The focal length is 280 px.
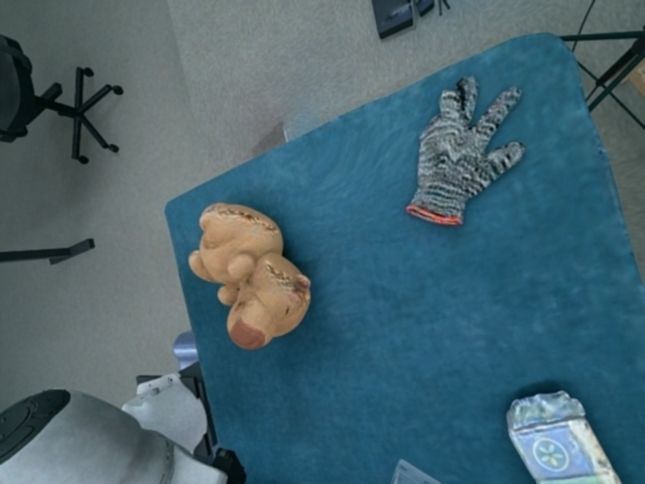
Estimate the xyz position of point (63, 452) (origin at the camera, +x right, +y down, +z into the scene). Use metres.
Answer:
(-0.194, 0.158, 0.210)

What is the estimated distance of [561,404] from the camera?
324mm

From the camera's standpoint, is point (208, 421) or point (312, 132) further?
point (208, 421)

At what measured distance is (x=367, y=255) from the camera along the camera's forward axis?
43.7 cm

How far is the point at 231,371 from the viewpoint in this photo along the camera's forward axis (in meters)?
0.569

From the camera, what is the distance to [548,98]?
0.334 metres

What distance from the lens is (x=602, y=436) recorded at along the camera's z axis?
332 mm

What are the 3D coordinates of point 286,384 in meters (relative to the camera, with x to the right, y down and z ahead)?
(-0.066, 0.262, 0.514)

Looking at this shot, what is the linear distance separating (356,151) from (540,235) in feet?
0.883

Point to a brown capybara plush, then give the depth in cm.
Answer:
(249, 262), 39.8 cm

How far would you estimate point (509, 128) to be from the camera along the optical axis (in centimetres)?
35.2

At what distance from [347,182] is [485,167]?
0.190 m

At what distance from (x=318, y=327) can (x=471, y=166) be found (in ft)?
1.101

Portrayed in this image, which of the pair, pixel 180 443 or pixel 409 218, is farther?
pixel 180 443

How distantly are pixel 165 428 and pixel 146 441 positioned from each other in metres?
0.338

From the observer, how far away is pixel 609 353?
1.067 ft

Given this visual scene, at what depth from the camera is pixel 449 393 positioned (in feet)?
1.310

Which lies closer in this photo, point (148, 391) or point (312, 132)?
point (312, 132)

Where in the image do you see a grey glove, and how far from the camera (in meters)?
[453,178], 0.373 meters
